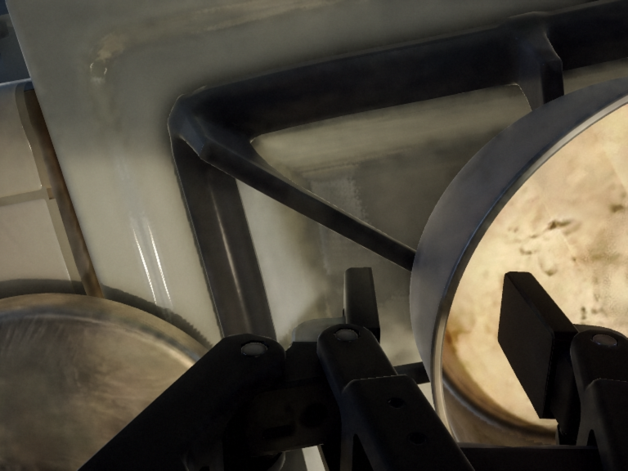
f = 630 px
### How much up or down, in gripper terms, separates the jaws' aim from the burner grate located at (x=527, y=55)? In cm, please. Answer in JSON. Count down as positive.
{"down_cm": -6.1}

### Does the hand's line of travel pass point (x=566, y=226) at a distance of 3 cm or less? Answer in JSON.
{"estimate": false}

### Looking at the image, does the burner grate located at (x=527, y=55) sit to the right of the end effector? Answer in JSON.
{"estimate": true}

### Before grasping point (x=118, y=357), what lateral and vertical alignment move is needed? In cm, please. Answer in JSON. Positive means right and down.
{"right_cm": -10.7, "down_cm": 4.7}

### What's the left-right, up-down, front-back correction to get the jaws on point (x=225, y=78)? In cm, please. Answer in JSON. Positive means right and down and forward.
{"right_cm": -6.7, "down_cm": -5.2, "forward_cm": 7.6}

### How far away along the pointing direction is the burner grate located at (x=527, y=55) from the gripper fingertips? In cm, please. Answer in JSON.
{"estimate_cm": 6.5}

